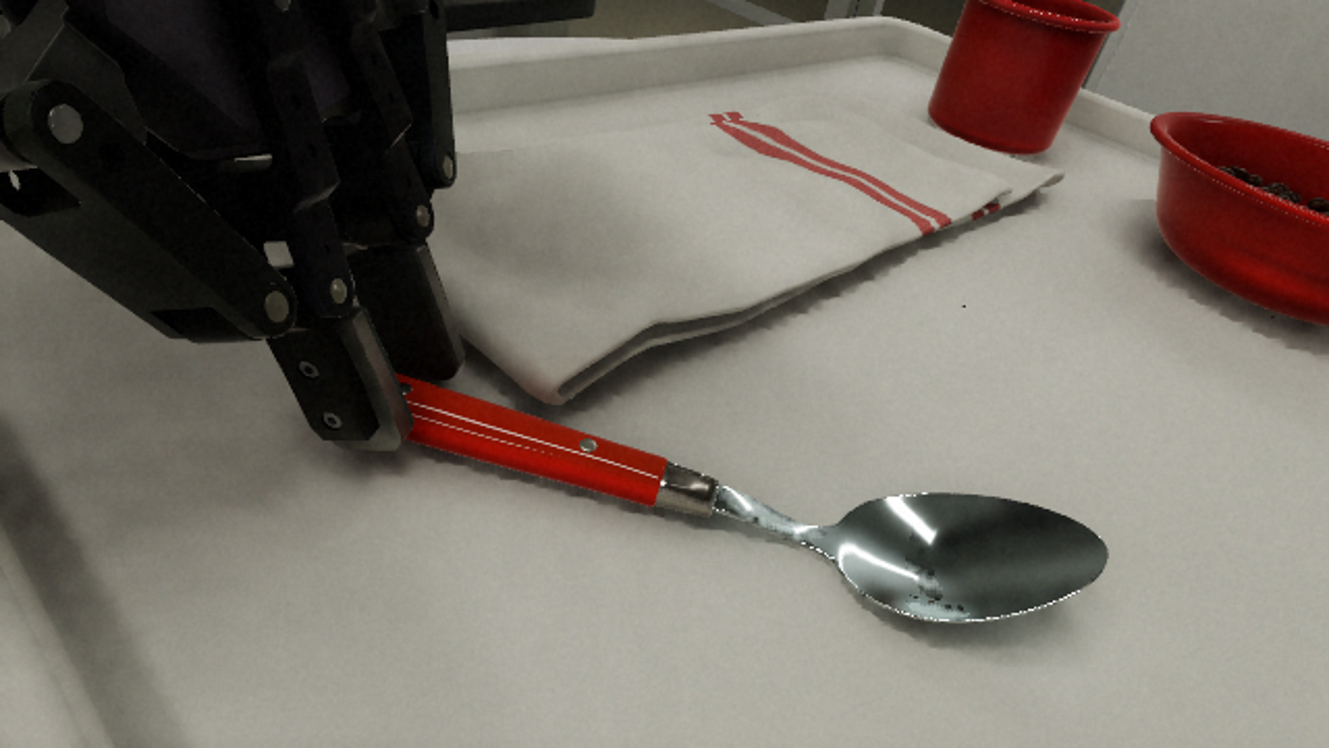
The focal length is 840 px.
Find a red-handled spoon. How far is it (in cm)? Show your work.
Pixel: (937, 541)
Edge pixels: (454, 454), (1089, 584)
Span in pixels = sqrt((1089 - 454)**2 + (584 - 454)**2) = 648 px
Actual span ~ 15.5 cm
Distance = focal length * actual span / span in pixels = 840 * 15.5 / 648 = 20.1 cm
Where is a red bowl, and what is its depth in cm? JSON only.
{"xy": [1240, 217], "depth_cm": 36.4}
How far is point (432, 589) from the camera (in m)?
0.184
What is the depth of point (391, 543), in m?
0.192
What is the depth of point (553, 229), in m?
0.305
